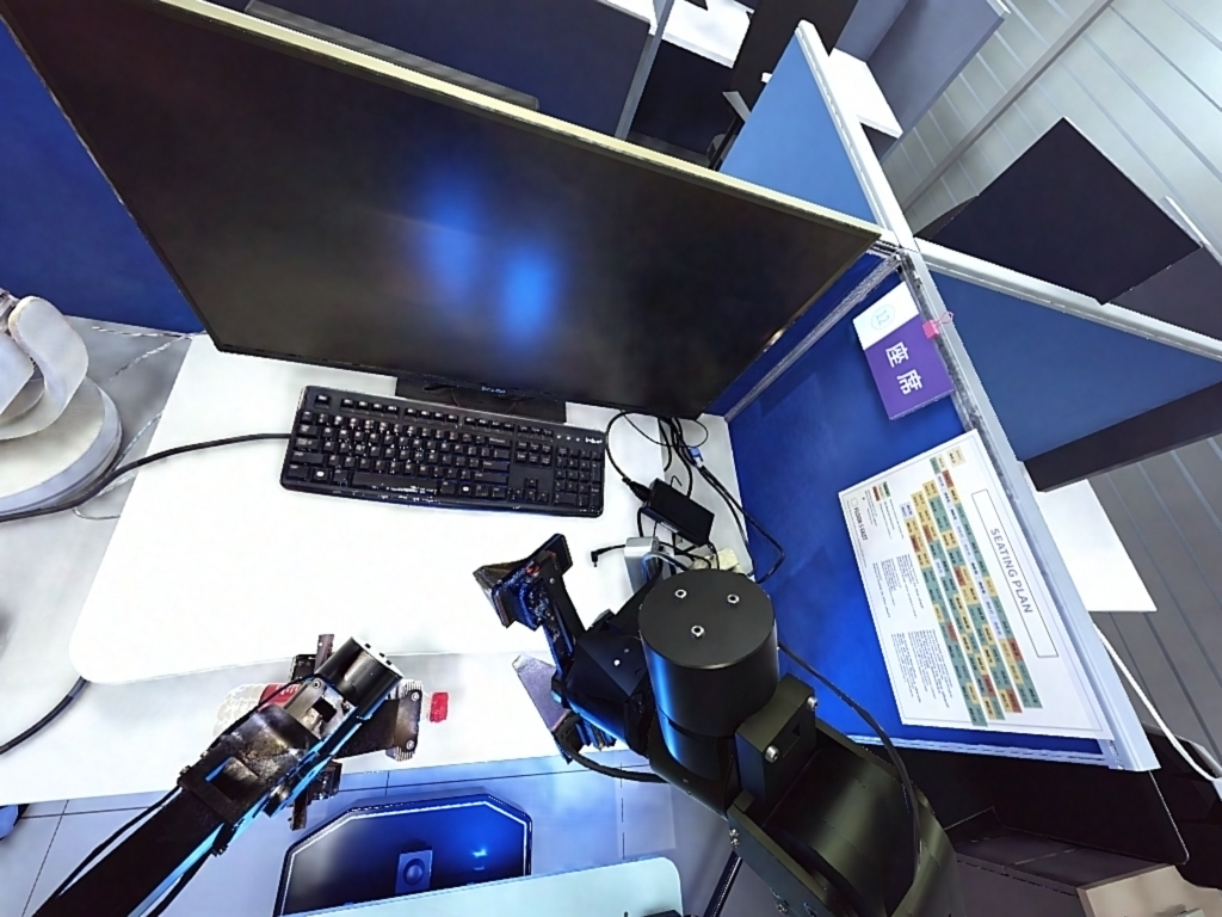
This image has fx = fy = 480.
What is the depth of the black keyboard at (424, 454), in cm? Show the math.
Real size ≈ 44.2 cm
Edges: (289, 436), (604, 479)
Size in pixels = sqrt((604 - 289)^2 + (479 - 436)^2) = 318 px
Depth = focal length * real size / size in pixels = 480 * 44.2 / 318 = 66.7 cm
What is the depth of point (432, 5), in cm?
54.2
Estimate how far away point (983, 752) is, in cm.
49.0
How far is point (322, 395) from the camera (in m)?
0.662
